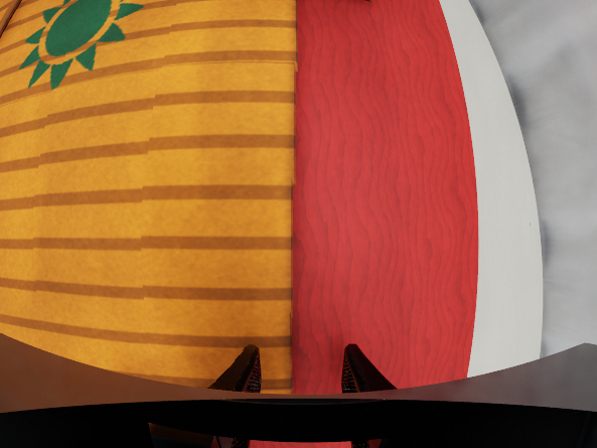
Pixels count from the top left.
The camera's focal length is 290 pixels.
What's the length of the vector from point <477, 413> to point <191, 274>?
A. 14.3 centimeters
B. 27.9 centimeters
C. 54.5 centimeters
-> A. 14.3 centimeters
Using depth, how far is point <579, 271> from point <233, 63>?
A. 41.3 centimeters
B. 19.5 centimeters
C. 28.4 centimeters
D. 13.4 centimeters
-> A. 41.3 centimeters
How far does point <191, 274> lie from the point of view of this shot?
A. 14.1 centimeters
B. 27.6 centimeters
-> A. 14.1 centimeters
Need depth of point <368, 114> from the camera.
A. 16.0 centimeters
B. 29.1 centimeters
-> A. 16.0 centimeters
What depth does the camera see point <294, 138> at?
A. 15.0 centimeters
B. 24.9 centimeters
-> A. 15.0 centimeters
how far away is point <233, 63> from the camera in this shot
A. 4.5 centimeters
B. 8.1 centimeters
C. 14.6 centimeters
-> C. 14.6 centimeters
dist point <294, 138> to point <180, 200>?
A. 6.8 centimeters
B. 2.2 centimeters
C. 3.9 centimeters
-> A. 6.8 centimeters
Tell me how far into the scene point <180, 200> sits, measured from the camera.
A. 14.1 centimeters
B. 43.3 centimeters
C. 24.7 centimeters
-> A. 14.1 centimeters
